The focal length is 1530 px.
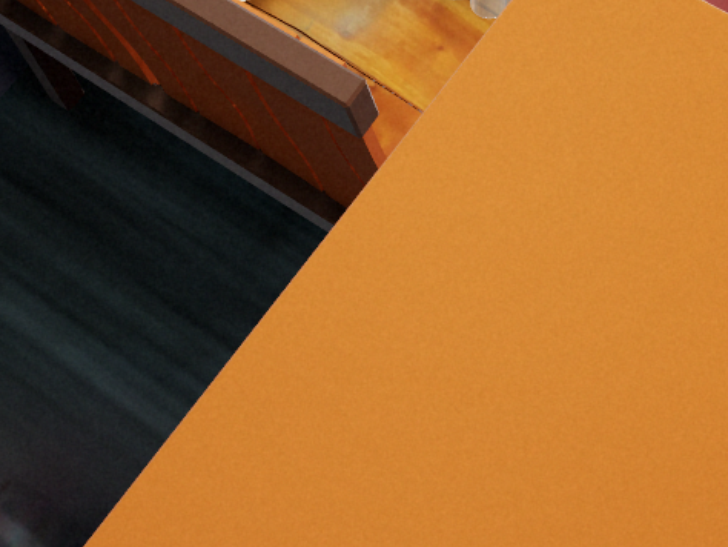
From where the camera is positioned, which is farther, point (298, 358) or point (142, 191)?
point (142, 191)

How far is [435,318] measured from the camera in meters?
0.939

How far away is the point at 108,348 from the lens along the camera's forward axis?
86.39 inches

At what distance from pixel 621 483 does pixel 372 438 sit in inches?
5.86

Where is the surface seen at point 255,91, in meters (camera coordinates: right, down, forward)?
(-0.107, -0.180, 1.511)

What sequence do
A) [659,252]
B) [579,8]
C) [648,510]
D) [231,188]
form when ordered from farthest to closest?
[231,188], [579,8], [659,252], [648,510]

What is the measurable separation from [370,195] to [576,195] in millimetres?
131

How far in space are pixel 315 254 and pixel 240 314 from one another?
48.53 inches

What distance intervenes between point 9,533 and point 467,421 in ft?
4.401

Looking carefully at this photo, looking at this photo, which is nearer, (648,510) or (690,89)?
(648,510)

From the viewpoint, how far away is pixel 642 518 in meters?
0.876

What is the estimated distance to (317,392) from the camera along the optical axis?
0.930 m

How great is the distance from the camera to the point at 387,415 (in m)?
0.919

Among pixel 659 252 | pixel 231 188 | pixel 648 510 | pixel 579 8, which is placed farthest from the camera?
pixel 231 188

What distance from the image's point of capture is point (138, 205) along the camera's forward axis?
227.7cm

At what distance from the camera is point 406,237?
96.2 centimetres

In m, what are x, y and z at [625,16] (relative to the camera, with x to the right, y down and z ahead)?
(0.173, -0.170, 1.003)

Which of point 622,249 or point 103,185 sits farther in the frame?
point 103,185

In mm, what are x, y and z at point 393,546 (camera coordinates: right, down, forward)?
(17, 158, 888)

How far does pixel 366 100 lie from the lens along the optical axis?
4.237 feet

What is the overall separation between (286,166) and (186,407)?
1.660ft

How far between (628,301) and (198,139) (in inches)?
38.50

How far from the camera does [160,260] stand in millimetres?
2237
